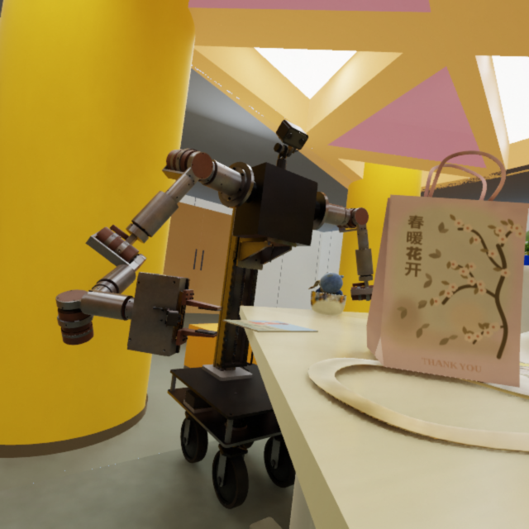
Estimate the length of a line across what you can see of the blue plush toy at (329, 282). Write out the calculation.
Actual size ≈ 8.4 cm
Edges: (315, 281), (342, 284)
Size in pixels = √((342 − 315)² + (284 − 281)²) = 27 px
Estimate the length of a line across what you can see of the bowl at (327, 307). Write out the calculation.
Actual size ≈ 10.2 cm
Edges: (310, 301), (344, 306)
Size in pixels = √((344 − 310)² + (306 − 301)²) = 34 px
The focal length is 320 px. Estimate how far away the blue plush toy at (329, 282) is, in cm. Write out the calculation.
Distance from the camera = focal length × actual size / size in pixels = 320 × 8.4 / 27 = 99.6 cm
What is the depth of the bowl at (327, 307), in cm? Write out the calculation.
Distance from the camera = focal length × actual size / size in pixels = 320 × 10.2 / 34 = 96.0 cm
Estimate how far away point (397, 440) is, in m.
0.193
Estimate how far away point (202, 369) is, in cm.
151.6
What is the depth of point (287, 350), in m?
0.409
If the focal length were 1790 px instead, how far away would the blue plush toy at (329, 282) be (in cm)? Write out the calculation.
Distance from the camera = focal length × actual size / size in pixels = 1790 × 8.4 / 27 = 556.9 cm
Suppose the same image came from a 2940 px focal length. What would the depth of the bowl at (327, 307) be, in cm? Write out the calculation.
Distance from the camera = focal length × actual size / size in pixels = 2940 × 10.2 / 34 = 882.0 cm
